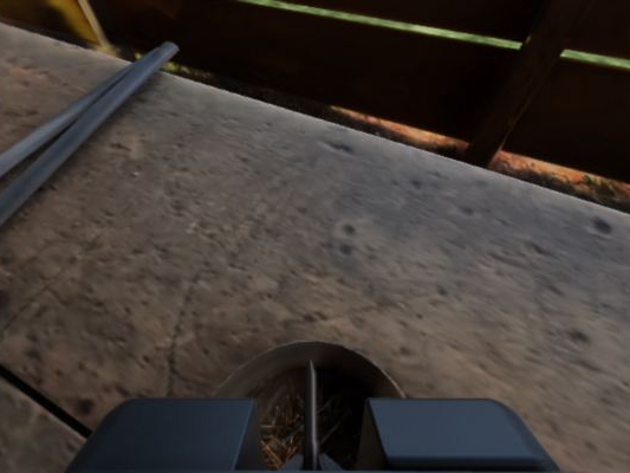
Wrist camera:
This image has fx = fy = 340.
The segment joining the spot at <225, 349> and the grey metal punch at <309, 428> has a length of 9.7 centimetres.
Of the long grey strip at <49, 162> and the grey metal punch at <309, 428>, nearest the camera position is the grey metal punch.
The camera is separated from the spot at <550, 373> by 21.2 centimetres.
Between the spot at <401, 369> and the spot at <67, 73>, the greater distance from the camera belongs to the spot at <67, 73>.
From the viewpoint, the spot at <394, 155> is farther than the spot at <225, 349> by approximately 9.9 centimetres.
